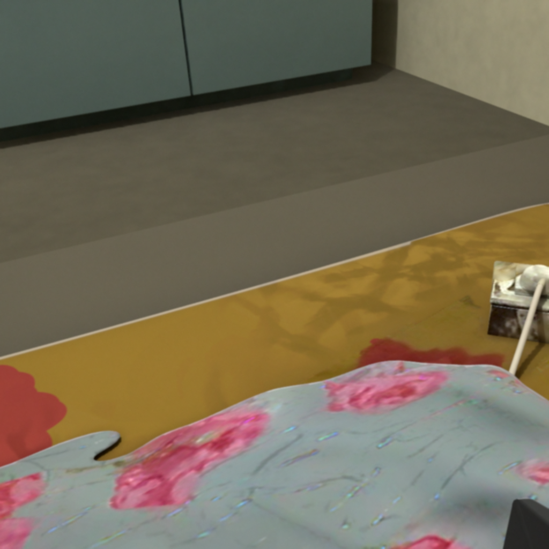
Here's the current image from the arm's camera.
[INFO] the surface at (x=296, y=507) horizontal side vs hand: right
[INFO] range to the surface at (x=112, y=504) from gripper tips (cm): 45.0
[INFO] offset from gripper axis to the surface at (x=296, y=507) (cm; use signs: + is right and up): [4.6, -27.3]
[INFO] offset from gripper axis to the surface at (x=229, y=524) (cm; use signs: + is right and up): [-0.6, -28.4]
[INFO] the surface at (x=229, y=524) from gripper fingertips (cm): 41.0
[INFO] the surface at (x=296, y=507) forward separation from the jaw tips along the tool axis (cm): 29.9
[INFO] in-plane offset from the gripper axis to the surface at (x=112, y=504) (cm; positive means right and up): [-10.2, -28.9]
